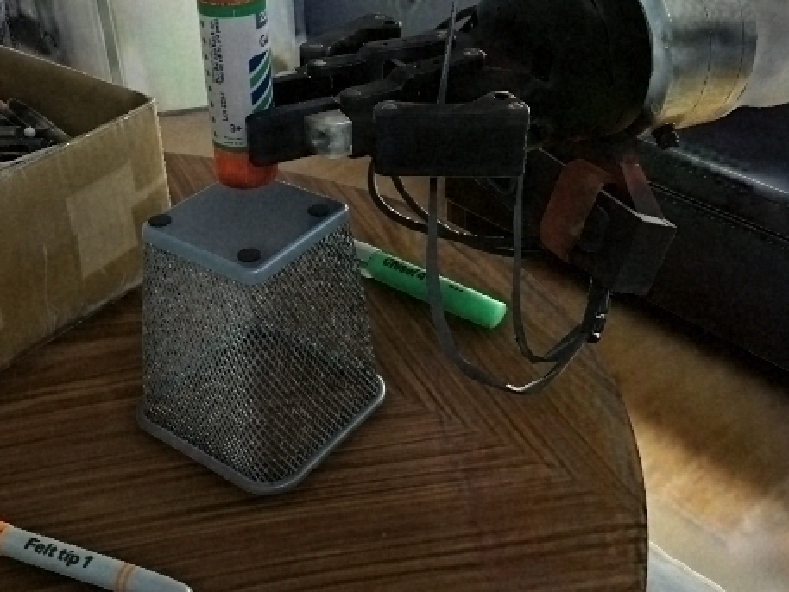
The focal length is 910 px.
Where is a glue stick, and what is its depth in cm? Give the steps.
Location: (232, 87)
Endpoints: (231, 3), (245, 189)
Apparent size = sqrt((245 - 231)^2 + (189 - 3)^2) = 187 px
Physical size ≈ 7.6 cm
Distance from the camera = focal length * physical size / apparent size = 910 * 7.6 / 187 = 37.0 cm
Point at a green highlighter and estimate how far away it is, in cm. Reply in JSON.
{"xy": [453, 297], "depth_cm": 50.7}
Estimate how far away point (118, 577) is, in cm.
36.1
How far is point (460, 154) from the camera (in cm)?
34.9
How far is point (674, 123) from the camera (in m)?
0.419
